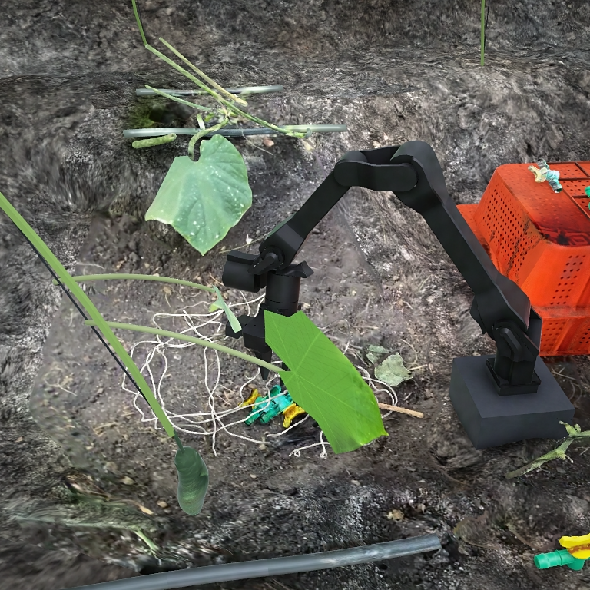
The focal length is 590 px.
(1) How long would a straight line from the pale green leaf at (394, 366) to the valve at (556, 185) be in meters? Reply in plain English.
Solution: About 0.469 metres, straight-line.
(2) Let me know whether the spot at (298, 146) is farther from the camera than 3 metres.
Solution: no
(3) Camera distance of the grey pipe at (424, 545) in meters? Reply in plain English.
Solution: I'd say 0.687 metres.
